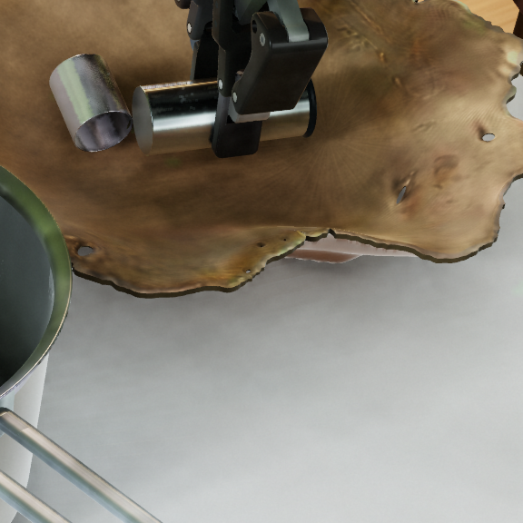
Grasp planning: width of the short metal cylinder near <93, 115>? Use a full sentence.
The span of the short metal cylinder near <93, 115> from edge to edge is 2.9 cm.
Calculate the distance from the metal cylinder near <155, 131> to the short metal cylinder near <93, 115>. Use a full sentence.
A string stretched from the metal cylinder near <155, 131> to the short metal cylinder near <93, 115> would measure 3.4 cm.
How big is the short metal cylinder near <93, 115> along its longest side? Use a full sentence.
At full length, the short metal cylinder near <93, 115> measures close to 4.7 cm.
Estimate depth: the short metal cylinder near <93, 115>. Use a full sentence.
The distance from the camera to the short metal cylinder near <93, 115> comes out to 84.5 cm.
